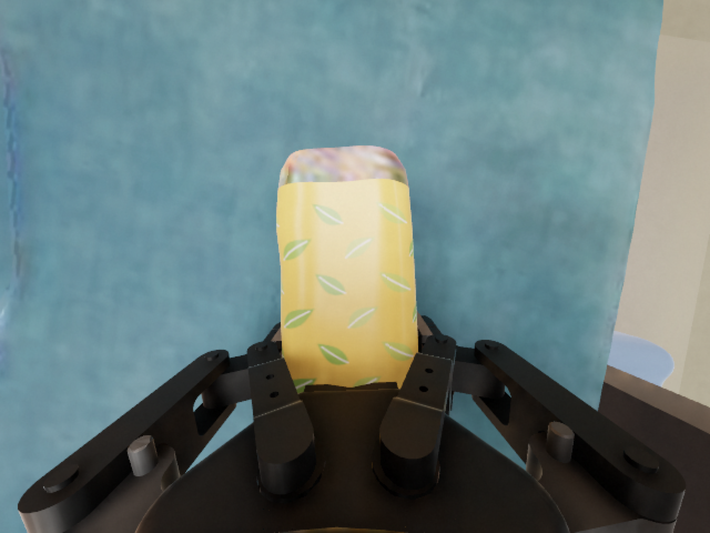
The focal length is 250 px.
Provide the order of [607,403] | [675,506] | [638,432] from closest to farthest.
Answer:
[675,506] → [638,432] → [607,403]

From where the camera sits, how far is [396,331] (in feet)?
0.32

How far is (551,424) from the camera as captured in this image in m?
0.06

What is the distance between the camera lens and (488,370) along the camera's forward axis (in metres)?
0.10

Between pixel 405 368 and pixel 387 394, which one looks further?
pixel 405 368

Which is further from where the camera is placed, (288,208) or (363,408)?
(288,208)

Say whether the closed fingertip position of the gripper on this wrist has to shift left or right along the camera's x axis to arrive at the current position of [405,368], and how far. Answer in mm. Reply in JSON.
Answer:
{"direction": "right", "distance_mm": 21}

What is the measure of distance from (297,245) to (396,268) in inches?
1.59

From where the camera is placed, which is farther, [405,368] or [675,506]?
[405,368]

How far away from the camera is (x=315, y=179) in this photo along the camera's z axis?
9.7 cm

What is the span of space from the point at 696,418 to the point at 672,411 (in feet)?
0.07

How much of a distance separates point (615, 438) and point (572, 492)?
0.055 feet

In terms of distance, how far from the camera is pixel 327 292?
0.10 metres

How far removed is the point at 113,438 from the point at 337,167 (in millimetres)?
106

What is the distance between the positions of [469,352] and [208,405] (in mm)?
109

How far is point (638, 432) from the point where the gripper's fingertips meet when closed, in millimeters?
346

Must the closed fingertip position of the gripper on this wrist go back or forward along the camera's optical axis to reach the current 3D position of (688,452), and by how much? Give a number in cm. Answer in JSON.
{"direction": "forward", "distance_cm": 7.2}

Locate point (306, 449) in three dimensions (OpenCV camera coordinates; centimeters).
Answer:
(-1.0, 3.7, 5.1)

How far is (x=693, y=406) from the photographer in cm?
28.9

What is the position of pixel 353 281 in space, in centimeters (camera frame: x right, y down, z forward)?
(-0.1, 0.6, 9.8)

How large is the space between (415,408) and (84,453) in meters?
0.08

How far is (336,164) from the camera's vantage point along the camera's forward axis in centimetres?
9.8

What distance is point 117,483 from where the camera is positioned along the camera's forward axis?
0.193ft

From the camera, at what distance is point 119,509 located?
55 millimetres

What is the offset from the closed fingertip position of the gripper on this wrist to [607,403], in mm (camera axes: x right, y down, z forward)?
(301, 127, 144)

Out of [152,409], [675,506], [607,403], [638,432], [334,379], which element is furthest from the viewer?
[607,403]

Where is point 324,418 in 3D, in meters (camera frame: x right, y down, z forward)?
(-0.008, 0.042, 0.069)
